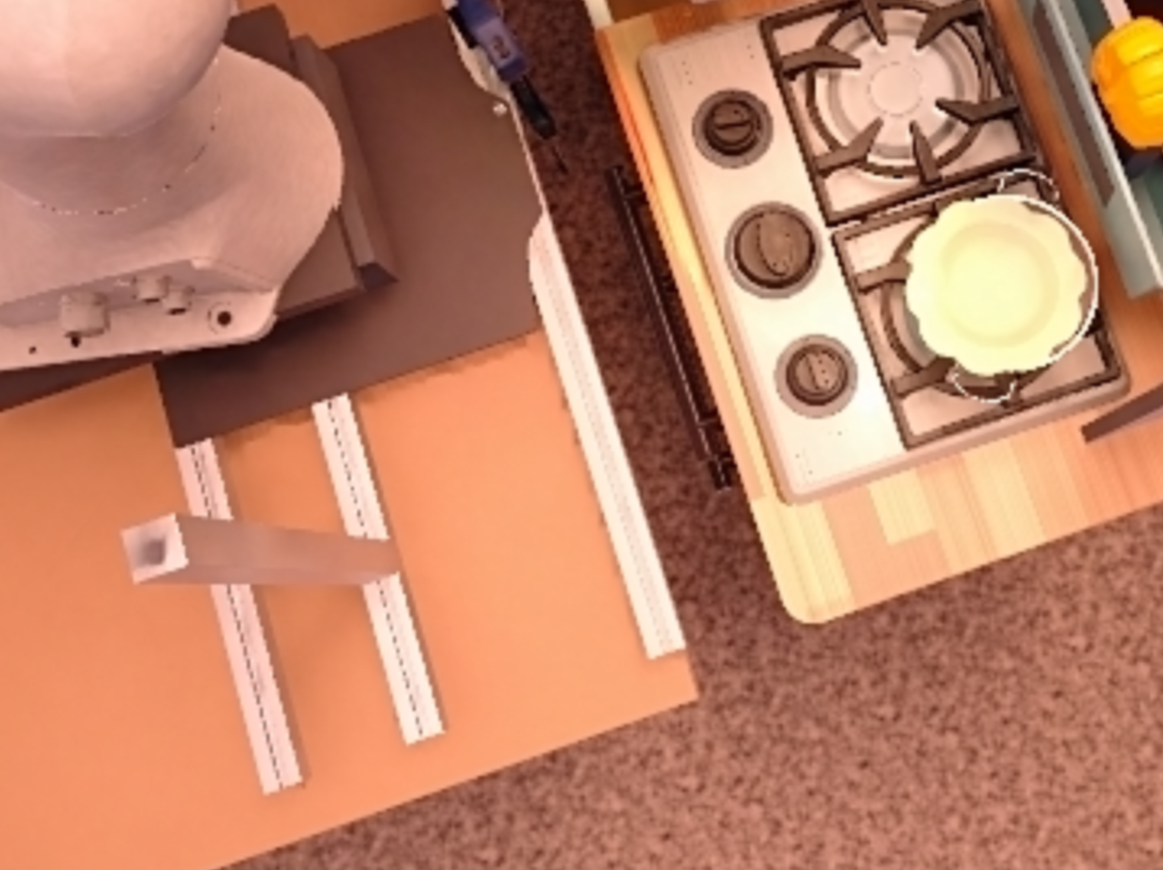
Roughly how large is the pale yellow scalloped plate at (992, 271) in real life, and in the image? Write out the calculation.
Actual size ≈ 9.8 cm
Opposite edges: (906, 298), (1084, 272)
Apparent size = √((1084 - 906)² + (298 - 272)²) = 180 px
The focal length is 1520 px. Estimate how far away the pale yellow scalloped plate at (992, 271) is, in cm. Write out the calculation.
Distance = focal length · actual size / apparent size = 1520 · 9.8 / 180 = 82.8 cm
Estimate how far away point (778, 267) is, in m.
0.890
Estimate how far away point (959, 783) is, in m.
1.375
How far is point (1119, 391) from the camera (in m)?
0.901
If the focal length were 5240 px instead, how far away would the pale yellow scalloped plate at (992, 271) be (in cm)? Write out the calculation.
Distance = focal length · actual size / apparent size = 5240 · 9.8 / 180 = 285.3 cm
